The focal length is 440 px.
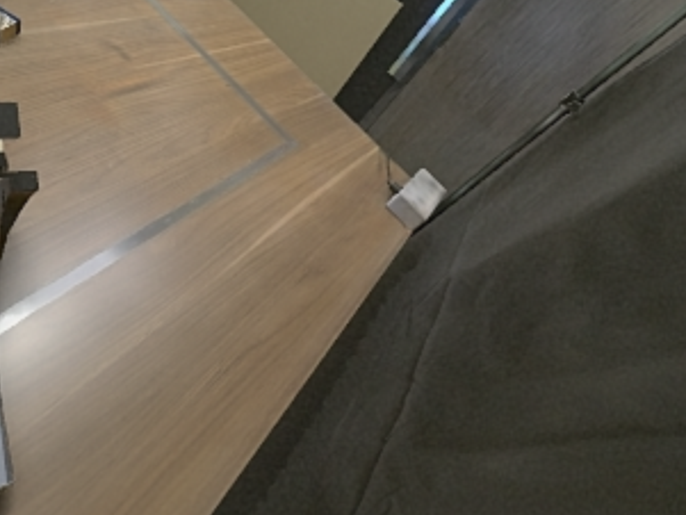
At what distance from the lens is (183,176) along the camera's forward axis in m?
0.607

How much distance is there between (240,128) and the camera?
72.9 centimetres

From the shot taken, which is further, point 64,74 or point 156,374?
point 64,74

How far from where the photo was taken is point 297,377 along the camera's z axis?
1.828 feet

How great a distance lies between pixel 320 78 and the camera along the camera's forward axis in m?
2.117

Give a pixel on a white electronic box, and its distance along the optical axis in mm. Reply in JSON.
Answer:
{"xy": [418, 206], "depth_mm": 832}

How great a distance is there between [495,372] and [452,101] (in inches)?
68.51

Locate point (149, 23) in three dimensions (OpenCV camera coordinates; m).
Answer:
(-0.353, -0.424, 0.732)

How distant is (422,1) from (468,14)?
0.196 metres

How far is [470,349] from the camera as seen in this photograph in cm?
54.8

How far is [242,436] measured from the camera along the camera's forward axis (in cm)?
48.4

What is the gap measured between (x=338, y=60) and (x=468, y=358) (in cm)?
183.9

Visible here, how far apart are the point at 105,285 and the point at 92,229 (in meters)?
0.075

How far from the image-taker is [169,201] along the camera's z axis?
1.880 feet

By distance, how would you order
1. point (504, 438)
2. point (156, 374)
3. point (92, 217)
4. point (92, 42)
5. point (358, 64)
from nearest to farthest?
point (504, 438)
point (156, 374)
point (92, 217)
point (92, 42)
point (358, 64)

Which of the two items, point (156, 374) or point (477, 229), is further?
point (477, 229)

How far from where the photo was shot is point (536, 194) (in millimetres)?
731

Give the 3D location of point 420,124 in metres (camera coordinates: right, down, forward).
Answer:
(0.357, -0.655, 2.108)
